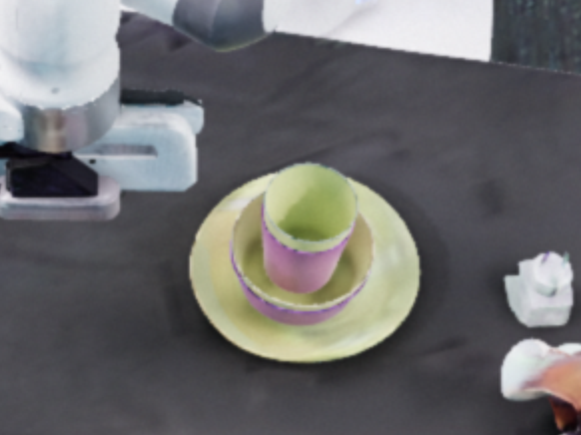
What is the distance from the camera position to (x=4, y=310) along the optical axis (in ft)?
4.868

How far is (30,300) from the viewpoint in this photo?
4.893ft

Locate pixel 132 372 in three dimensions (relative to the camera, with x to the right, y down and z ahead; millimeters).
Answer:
(-128, 125, 1465)

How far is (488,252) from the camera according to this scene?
1.565 m

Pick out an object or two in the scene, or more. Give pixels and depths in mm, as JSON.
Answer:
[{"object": "white plug adapter", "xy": [542, 306], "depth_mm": 1509}, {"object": "purple cup", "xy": [298, 266], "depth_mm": 1448}, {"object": "purple bowl", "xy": [290, 318], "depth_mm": 1473}]

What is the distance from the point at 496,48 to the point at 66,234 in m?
1.034

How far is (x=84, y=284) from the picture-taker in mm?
1505

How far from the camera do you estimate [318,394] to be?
147.2 cm

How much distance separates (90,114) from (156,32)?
17.93 inches

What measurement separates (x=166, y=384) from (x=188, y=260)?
4.70 inches

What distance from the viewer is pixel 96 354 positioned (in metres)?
1.470

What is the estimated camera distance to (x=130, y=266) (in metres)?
1.519

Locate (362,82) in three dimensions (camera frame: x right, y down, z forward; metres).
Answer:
(0.066, -0.124, 1.653)

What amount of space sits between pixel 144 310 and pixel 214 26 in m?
0.381

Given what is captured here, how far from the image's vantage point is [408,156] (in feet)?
5.289
